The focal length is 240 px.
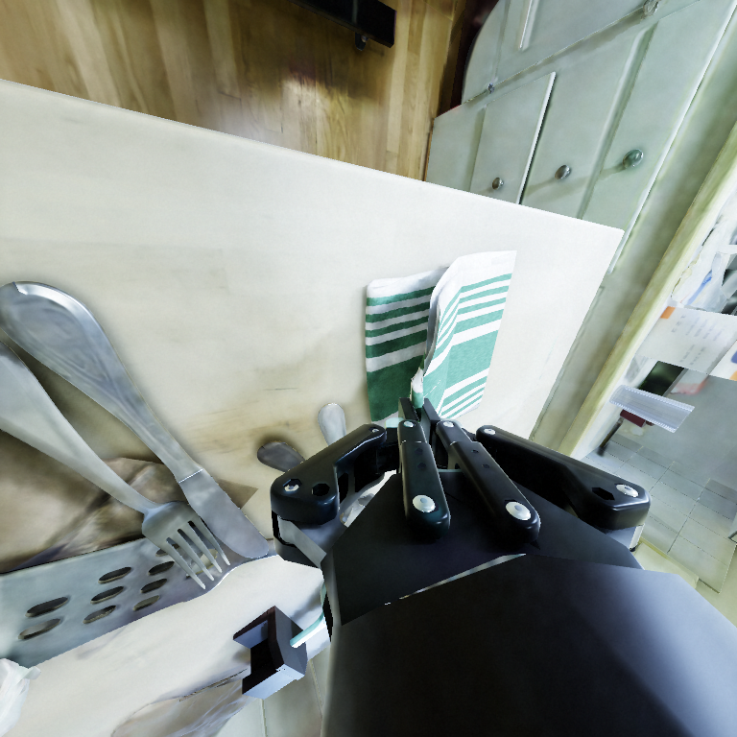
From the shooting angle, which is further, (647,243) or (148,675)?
(647,243)

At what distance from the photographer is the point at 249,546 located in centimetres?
21.1

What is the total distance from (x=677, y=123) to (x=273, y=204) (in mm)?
862

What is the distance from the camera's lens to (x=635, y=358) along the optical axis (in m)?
0.67

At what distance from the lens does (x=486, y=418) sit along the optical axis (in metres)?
0.35

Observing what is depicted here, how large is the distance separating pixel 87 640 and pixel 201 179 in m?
0.29

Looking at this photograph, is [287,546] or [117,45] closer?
[287,546]

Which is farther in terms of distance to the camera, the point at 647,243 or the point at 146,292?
the point at 647,243

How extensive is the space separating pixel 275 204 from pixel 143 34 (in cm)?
97.8

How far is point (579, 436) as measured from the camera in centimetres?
72.8

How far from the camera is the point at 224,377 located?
14.9 centimetres

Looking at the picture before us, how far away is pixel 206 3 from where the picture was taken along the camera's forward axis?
23.94 inches

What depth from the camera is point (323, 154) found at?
2.800 feet

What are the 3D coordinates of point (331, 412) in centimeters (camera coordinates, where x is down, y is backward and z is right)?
(3.5, -19.7, -3.0)

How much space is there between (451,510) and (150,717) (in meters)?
0.44

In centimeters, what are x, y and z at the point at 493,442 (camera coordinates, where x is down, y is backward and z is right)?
(3.4, -11.1, 5.7)

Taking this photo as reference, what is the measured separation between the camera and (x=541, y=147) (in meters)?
0.69
